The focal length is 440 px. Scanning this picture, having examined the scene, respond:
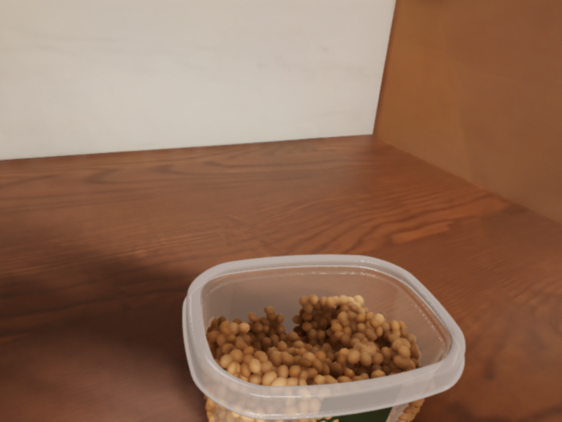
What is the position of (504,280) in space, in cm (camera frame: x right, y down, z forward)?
(23.6, 7.3, 46.3)

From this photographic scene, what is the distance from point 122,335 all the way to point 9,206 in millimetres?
246

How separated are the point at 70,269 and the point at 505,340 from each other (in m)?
0.384

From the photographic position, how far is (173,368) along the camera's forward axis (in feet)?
1.005

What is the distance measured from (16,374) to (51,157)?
0.390 metres

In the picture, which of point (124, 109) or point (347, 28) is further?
point (347, 28)

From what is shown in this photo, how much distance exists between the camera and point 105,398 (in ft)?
0.914

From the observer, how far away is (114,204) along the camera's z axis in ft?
1.654

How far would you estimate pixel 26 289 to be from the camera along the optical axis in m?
0.360

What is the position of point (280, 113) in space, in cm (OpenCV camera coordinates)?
(-0.1, -17.0, 76.6)

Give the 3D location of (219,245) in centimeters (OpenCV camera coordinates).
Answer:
(-6.4, 3.5, 45.6)

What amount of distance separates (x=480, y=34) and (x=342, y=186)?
31.3 cm

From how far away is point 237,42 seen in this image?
0.668 meters

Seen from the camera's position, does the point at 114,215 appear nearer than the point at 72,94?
Yes

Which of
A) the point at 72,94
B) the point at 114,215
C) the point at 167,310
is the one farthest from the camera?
the point at 72,94

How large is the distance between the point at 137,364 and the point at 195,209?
238 mm

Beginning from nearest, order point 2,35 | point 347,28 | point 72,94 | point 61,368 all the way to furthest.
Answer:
point 61,368
point 2,35
point 72,94
point 347,28

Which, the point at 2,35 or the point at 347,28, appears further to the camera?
the point at 347,28

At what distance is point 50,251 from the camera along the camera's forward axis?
0.409m

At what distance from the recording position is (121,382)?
0.290 m

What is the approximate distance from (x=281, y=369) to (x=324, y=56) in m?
0.632

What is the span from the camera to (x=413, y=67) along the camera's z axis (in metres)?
0.779

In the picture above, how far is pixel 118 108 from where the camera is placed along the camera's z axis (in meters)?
0.621
